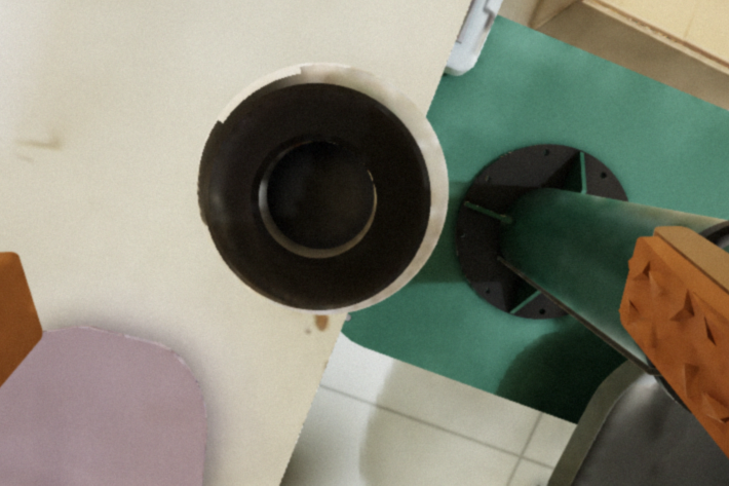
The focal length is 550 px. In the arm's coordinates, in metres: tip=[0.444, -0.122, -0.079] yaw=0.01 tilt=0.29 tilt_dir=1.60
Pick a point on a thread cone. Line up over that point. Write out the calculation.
Thread cone: at (362, 212)
Going straight down, the gripper lands at: (332, 263)
Gap right in the picture ≈ 0.005 m
Gap up in the picture ≈ 0.006 m
Picture right, in the arm's axes = (cos(yaw), sin(yaw)) = (cos(0.01), sin(0.01)) = (1.000, 0.010)
Picture up, in the arm's axes = (-sin(yaw), cos(yaw)) = (-0.010, 1.000)
Move = gap right × picture right + gap up × picture up = 0.005 × (1.000, 0.010) + 0.006 × (-0.010, 1.000) = (0.005, 0.006) m
New position = tip + move = (0.444, -0.122) + (0.005, 0.006) = (0.449, -0.116) m
Length of the move = √(0.005² + 0.006²) = 0.008 m
Lined up to begin with (within 0.02 m)? 0.008 < 0.02, so yes
